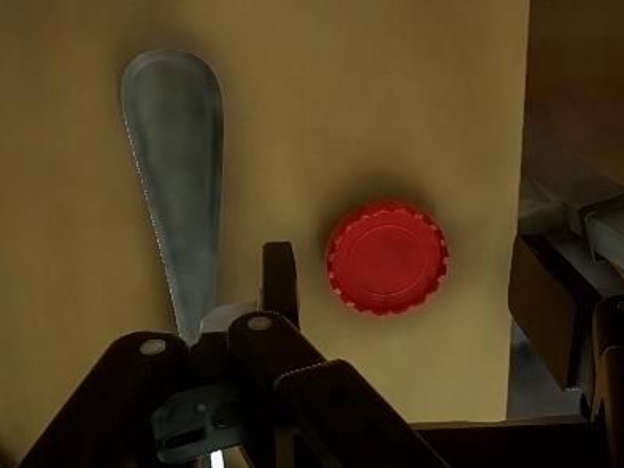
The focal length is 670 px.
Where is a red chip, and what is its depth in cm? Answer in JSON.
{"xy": [378, 253], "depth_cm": 17.6}
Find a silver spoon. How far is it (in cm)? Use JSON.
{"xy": [189, 102], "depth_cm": 15.8}
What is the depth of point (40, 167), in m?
0.163
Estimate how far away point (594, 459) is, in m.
0.092
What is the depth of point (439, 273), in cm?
17.9
